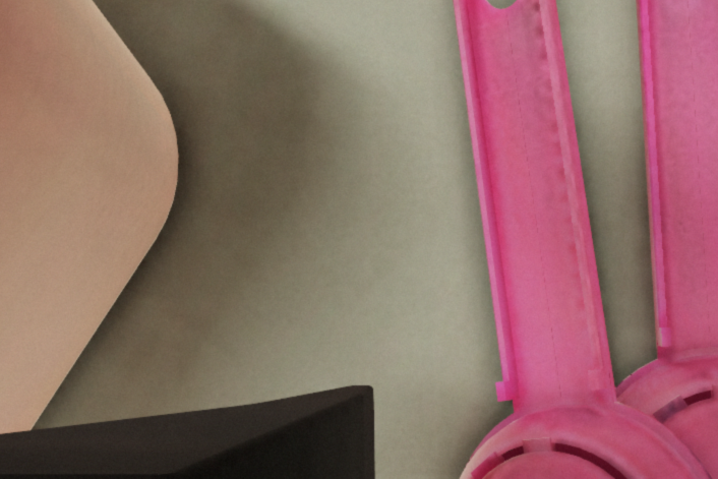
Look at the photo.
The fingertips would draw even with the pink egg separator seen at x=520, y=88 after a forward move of 13 centimetres.
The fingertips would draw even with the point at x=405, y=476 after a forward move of 11 centimetres.
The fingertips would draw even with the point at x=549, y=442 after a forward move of 9 centimetres.
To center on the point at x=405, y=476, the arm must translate left.
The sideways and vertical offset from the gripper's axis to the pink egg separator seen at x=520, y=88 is 1 centimetre right and 2 centimetres up.
